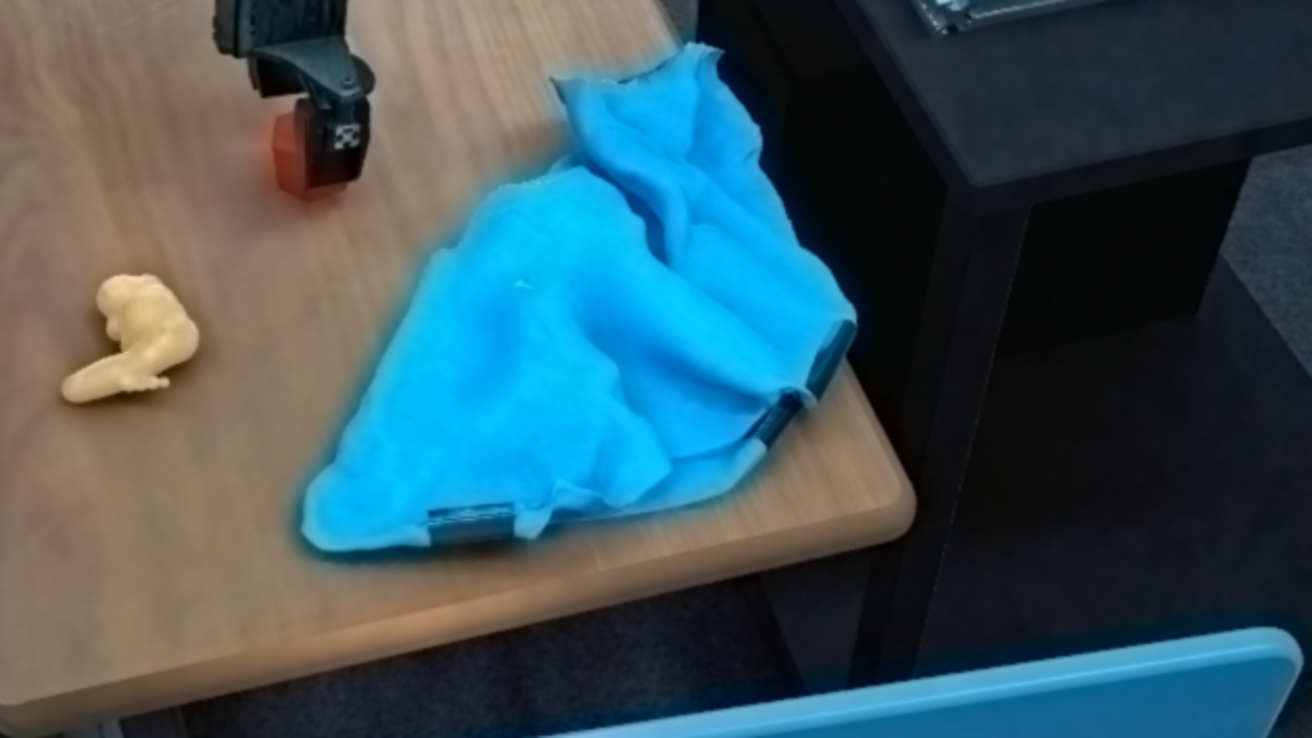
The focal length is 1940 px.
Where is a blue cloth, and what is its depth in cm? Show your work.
Pixel: (558, 387)
Edges: (443, 248), (762, 457)
Apparent size = √((762 - 443)² + (457 - 248)²) = 381 px
Real size ≈ 14.5 cm
Distance = focal length × real size / apparent size = 1940 × 14.5 / 381 = 73.8 cm
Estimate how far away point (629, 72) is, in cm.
87.6
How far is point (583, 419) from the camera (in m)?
0.716
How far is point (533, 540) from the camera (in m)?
0.700
